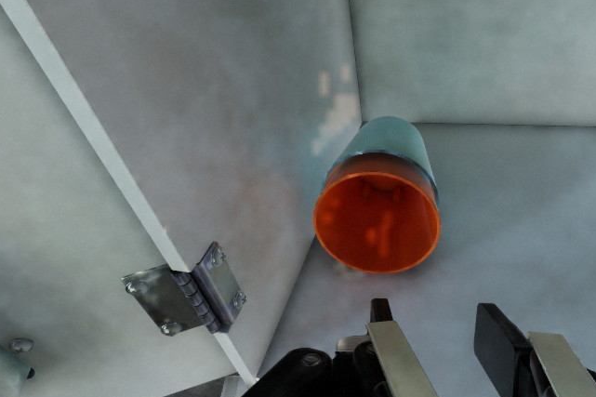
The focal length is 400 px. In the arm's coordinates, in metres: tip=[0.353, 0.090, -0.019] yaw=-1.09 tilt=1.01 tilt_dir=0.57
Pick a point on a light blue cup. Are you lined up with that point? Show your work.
Light blue cup: pixel (406, 140)
Where the gripper would land, going straight down: (429, 392)
Offset right in the image ≈ -0.001 m
Offset up in the image ≈ 0.137 m
Image right, in the arm's axes = (cos(yaw), sin(yaw)) = (cos(-1.09), sin(-1.09)) = (0.462, -0.887)
Image up, in the arm's axes = (-sin(yaw), cos(yaw)) = (0.887, 0.462)
Move = offset right · image right + offset up · image up = -0.001 · (0.462, -0.887) + 0.137 · (0.887, 0.462) = (0.121, 0.064) m
Target = tip + move = (0.353, 0.090) + (0.121, 0.064) = (0.474, 0.154) m
Distance to move = √(0.121² + 0.064²) = 0.137 m
Lined up (within 0.02 m)? 0.137 ≥ 0.02, so no
